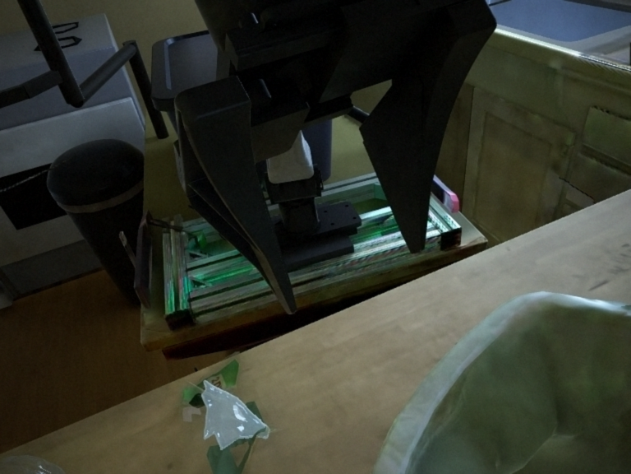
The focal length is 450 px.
Question: distance camera point 80,381
(Unit: m)
Answer: 1.62 metres

Question: distance camera the crumpled plastic wrapper at 234,399
(Unit: m)
Answer: 0.41 metres

Question: distance camera point 87,226
(Unit: m)
Answer: 1.59 metres

Question: distance camera point 527,144
(Unit: m)
Answer: 1.36 metres

Question: distance camera point 514,395
(Unit: m)
Answer: 0.25 metres

Question: distance camera point 519,17
(Unit: m)
Answer: 1.75 metres

Question: Which is the more distant of point 380,318 and point 594,15?
Answer: point 594,15

